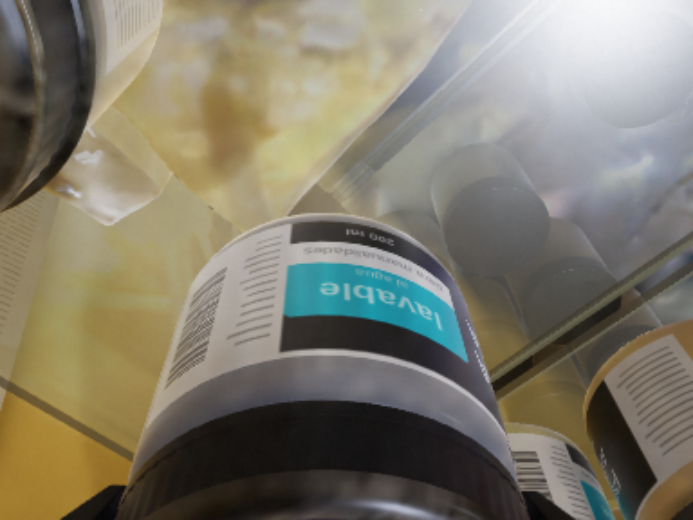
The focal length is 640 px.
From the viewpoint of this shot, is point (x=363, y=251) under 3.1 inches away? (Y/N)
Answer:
N
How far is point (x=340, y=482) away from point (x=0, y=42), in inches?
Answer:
2.9 inches
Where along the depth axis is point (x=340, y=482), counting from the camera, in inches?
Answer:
3.1 inches
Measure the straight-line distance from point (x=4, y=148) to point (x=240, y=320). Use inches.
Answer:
1.8 inches
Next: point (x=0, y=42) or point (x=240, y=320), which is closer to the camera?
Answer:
point (x=0, y=42)
